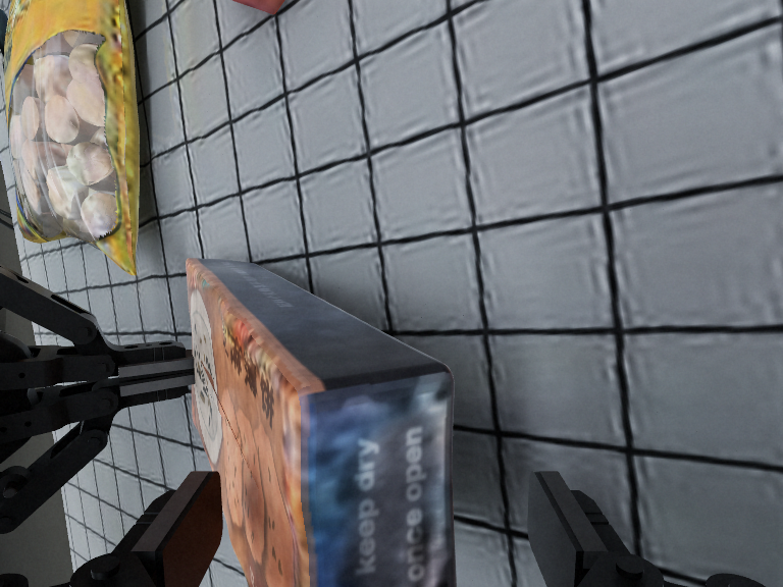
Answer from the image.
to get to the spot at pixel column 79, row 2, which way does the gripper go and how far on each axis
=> Shift 17.6 centimeters left, 19.7 centimeters up and 18.9 centimeters forward.
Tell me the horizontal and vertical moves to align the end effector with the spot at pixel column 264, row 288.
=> Translate 4.5 centimeters left and 4.9 centimeters up.
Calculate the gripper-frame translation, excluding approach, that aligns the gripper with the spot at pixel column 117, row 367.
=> Translate 12.8 centimeters left and 0.4 centimeters up.
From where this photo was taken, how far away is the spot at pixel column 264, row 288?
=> Somewhere near 20.9 centimeters.
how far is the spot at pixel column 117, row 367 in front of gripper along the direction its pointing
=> About 10.6 centimeters along the axis.
